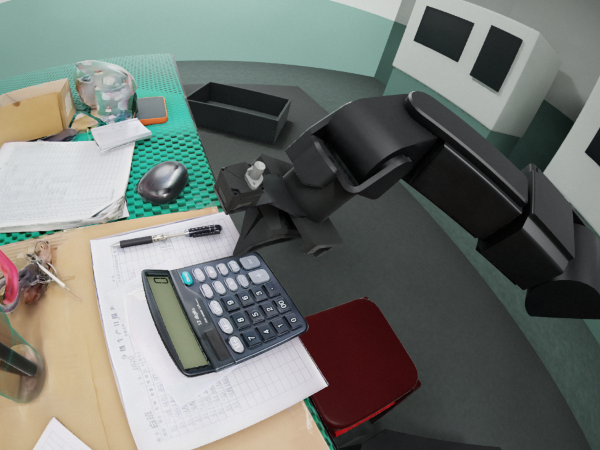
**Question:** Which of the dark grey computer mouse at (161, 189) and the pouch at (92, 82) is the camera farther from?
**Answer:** The pouch

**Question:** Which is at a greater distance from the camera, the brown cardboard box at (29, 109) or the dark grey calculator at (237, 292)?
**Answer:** The brown cardboard box

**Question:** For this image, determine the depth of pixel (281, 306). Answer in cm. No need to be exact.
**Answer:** 31 cm

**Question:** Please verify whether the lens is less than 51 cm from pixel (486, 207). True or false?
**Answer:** True

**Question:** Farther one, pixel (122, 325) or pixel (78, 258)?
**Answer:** Pixel (78, 258)

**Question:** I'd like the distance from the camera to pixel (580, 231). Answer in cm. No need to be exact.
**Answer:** 23 cm

